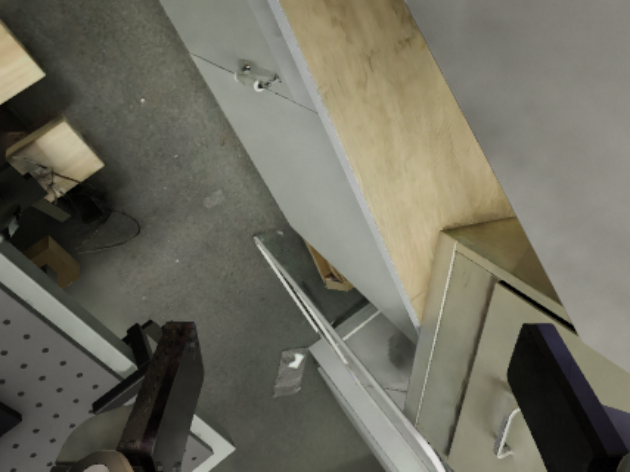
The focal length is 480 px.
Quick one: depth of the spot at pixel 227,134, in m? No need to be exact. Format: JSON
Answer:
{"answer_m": 1.4}
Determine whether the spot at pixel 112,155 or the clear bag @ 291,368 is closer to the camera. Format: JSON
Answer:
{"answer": "spot at pixel 112,155"}
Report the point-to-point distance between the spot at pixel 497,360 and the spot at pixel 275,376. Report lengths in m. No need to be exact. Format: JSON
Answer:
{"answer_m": 1.4}
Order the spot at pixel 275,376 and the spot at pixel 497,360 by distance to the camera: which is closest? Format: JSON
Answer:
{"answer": "spot at pixel 497,360"}
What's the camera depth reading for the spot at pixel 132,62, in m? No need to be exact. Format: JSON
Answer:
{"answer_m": 1.2}
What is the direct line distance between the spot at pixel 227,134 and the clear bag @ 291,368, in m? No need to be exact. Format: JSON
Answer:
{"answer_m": 1.0}
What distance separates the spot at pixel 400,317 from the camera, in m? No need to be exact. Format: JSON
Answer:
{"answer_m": 1.0}
